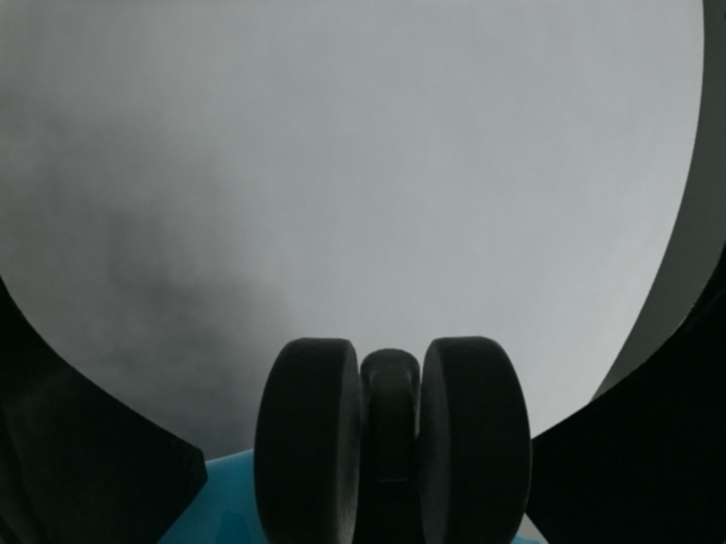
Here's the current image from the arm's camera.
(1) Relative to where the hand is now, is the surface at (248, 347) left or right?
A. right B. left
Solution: B
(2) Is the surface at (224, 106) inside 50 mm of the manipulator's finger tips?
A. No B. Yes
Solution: A
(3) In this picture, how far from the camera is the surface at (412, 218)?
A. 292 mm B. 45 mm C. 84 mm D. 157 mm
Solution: D
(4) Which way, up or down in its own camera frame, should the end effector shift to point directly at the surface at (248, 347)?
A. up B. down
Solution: A
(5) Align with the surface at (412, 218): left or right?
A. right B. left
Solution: A
